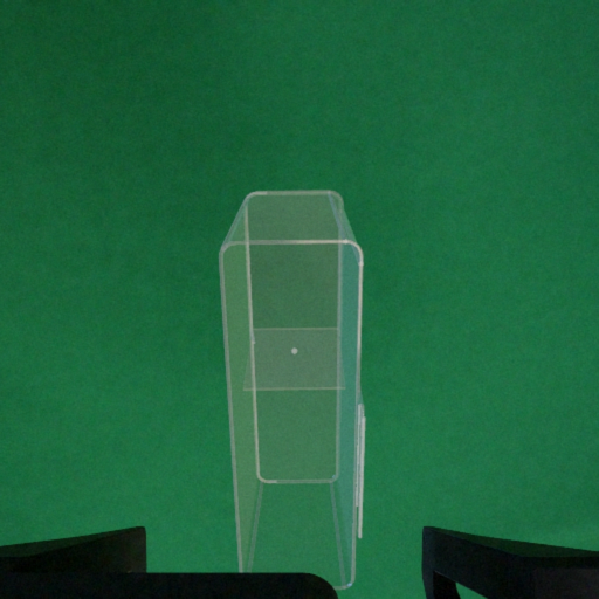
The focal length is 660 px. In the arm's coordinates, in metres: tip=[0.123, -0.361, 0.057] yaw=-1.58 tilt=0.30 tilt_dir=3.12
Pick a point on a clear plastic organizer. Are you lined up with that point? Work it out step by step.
Clear plastic organizer: pixel (291, 370)
Where the gripper would land: (290, 345)
Offset right in the picture ≈ 0.001 m
Offset up in the picture ≈ 0.009 m, ignoring height (the point only appears below the landing spot because of the viewpoint)
Picture right, in the arm's axes = (cos(yaw), sin(yaw)) = (cos(-1.58), sin(-1.58)) = (-0.009, -1.000)
Picture up, in the arm's axes = (-sin(yaw), cos(yaw)) = (1.000, -0.009)
Move = offset right * picture right + offset up * picture up = 0.001 * (-0.009, -1.000) + 0.009 * (1.000, -0.009) = (0.009, -0.001) m
New position = tip + move = (0.123, -0.361) + (0.009, -0.001) = (0.132, -0.362) m
Distance to move = sqrt(0.009^2 + (-0.001)^2) = 0.009 m
Lined up (within 0.02 m)? 0.009 < 0.02, so yes
